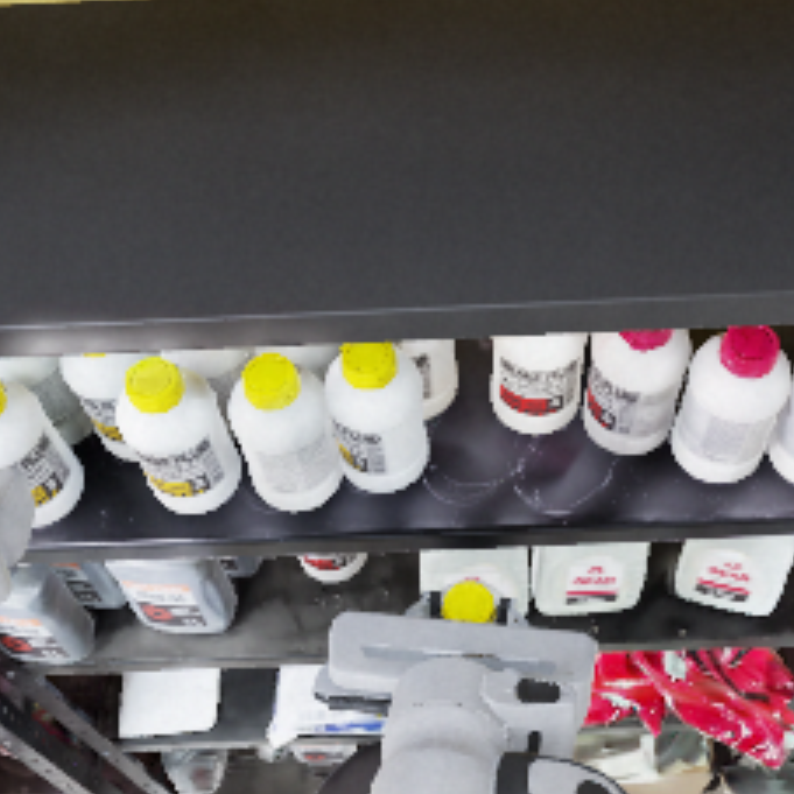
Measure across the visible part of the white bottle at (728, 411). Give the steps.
True size ≈ 7.3 cm
Edges: (682, 397), (772, 424)
Size in pixels = √((772 - 682)² + (424 - 397)²) = 94 px
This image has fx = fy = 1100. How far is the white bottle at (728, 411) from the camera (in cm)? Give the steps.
Depth = focal length · true size / size in pixels = 1100 · 7.3 / 94 = 85.4 cm
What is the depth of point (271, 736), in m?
1.487
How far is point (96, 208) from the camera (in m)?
0.702
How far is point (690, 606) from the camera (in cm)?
119.9
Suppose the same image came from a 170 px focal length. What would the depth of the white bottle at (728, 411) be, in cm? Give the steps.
Depth = focal length · true size / size in pixels = 170 · 7.3 / 94 = 13.2 cm
